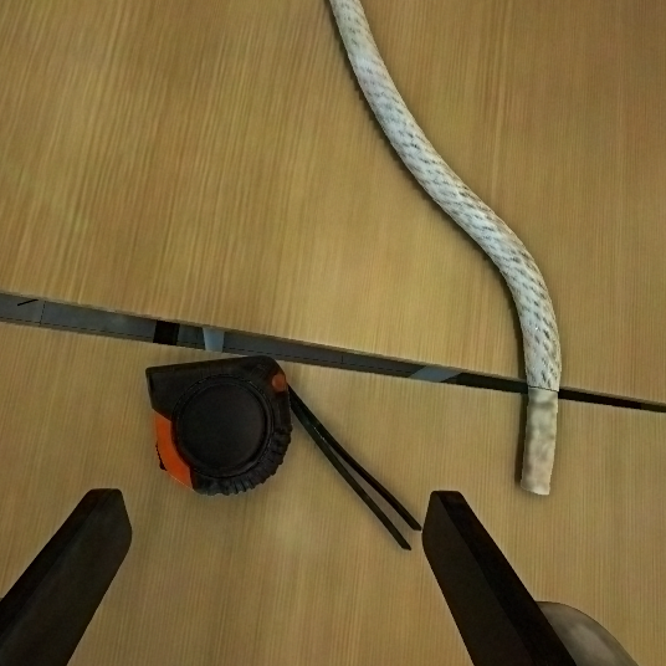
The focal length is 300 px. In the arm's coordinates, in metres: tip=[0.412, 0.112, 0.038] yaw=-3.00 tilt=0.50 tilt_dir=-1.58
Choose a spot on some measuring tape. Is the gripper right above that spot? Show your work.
Measuring tape: at (247, 403)
Going straight down, the gripper lands at: (274, 445)
Offset right in the picture ≈ -0.013 m
Offset up in the picture ≈ 0.021 m
Picture right, in the arm's axes = (cos(yaw), sin(yaw)) = (cos(-3.00), sin(-3.00)) = (-0.990, -0.141)
Picture up, in the arm's axes = (-sin(yaw), cos(yaw)) = (0.141, -0.990)
Move = offset right × picture right + offset up × picture up = -0.013 × (-0.990, -0.141) + 0.021 × (0.141, -0.990) = (0.016, -0.019) m
New position = tip + move = (0.412, 0.112) + (0.016, -0.019) = (0.428, 0.093) m
Length of the move = √(0.016² + (-0.019)²) = 0.025 m
Lined up (within 0.02 m)? 0.025 ≥ 0.02, so no
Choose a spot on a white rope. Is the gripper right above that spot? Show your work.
White rope: at (497, 249)
Going straight down, the gripper lands at: (274, 445)
Offset right in the picture ≈ 0.148 m
Offset up in the picture ≈ 0.119 m
Picture right, in the arm's axes = (cos(yaw), sin(yaw)) = (cos(-3.00), sin(-3.00)) = (-0.990, -0.141)
Picture up, in the arm's axes = (-sin(yaw), cos(yaw)) = (0.141, -0.990)
Move = offset right × picture right + offset up × picture up = 0.148 × (-0.990, -0.141) + 0.119 × (0.141, -0.990) = (-0.130, -0.139) m
New position = tip + move = (0.412, 0.112) + (-0.130, -0.139) = (0.282, -0.027) m
Length of the move = √((-0.130)² + (-0.139)²) = 0.190 m
Lined up (within 0.02 m)? 0.190 ≥ 0.02, so no
